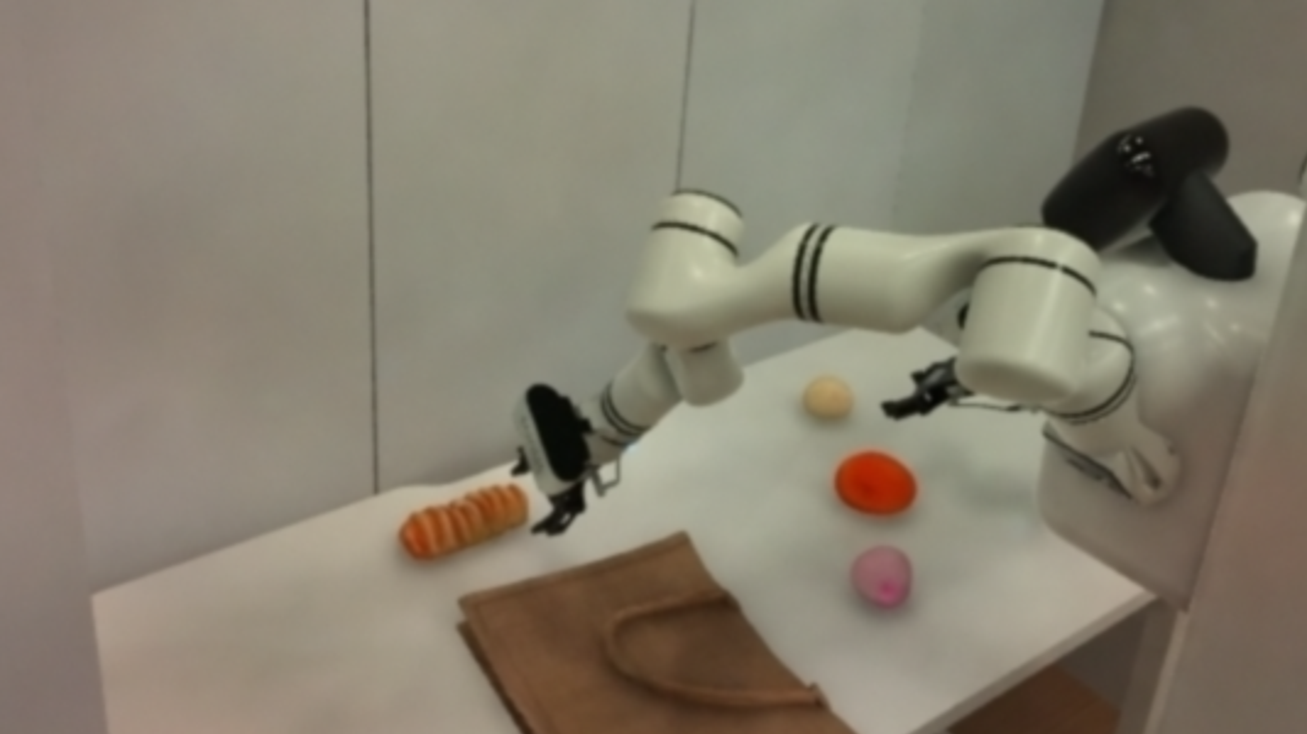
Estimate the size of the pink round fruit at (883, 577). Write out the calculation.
Physical size: about 6.5 cm
Opposite edges: (849, 577), (912, 577)
Size in the image = 912 - 849 = 63 px
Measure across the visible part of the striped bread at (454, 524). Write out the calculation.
Physical size: about 14.4 cm
Opposite edges: (401, 544), (528, 498)
Size in the image = sqrt((528 - 401)^2 + (544 - 498)^2) = 135 px
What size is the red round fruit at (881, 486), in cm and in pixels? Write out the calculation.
Physical size: about 9.4 cm
Opposite edges: (839, 466), (912, 502)
Size in the image = sqrt((912 - 839)^2 + (502 - 466)^2) = 81 px
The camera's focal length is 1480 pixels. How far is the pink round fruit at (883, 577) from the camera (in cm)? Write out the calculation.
Distance from the camera = focal length * physical size / size in the image = 1480 * 6.5 / 63 = 152.7 cm
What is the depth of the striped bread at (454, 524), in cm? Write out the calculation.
Distance from the camera = focal length * physical size / size in the image = 1480 * 14.4 / 135 = 157.9 cm
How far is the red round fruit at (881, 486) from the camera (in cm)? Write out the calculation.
Distance from the camera = focal length * physical size / size in the image = 1480 * 9.4 / 81 = 171.8 cm
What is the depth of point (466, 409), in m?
1.677
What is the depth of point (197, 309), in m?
1.407
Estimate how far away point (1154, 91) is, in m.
2.184
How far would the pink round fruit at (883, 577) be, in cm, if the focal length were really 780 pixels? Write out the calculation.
Distance from the camera = focal length * physical size / size in the image = 780 * 6.5 / 63 = 80.5 cm
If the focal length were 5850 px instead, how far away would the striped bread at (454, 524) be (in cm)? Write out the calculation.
Distance from the camera = focal length * physical size / size in the image = 5850 * 14.4 / 135 = 624.0 cm
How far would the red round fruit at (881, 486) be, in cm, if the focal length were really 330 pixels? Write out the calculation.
Distance from the camera = focal length * physical size / size in the image = 330 * 9.4 / 81 = 38.3 cm
